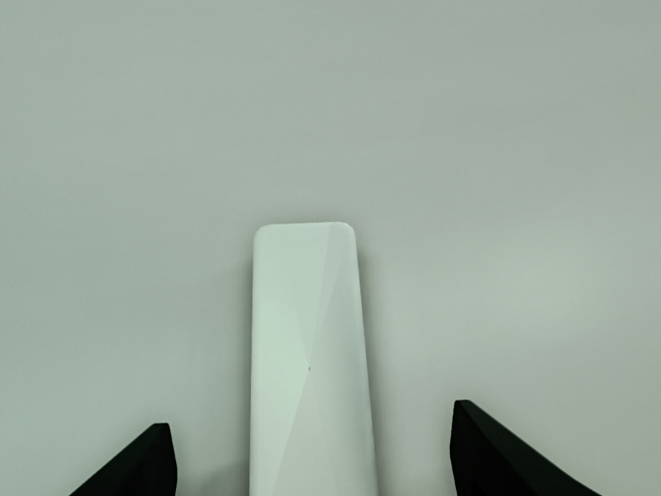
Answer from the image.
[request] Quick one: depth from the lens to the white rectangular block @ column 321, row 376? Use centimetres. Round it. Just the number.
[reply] 12
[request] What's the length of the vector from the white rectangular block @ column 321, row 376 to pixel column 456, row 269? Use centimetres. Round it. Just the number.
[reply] 5
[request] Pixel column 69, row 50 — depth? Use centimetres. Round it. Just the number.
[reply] 18
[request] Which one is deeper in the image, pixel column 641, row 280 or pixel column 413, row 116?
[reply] pixel column 413, row 116
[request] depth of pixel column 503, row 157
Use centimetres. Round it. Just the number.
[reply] 16
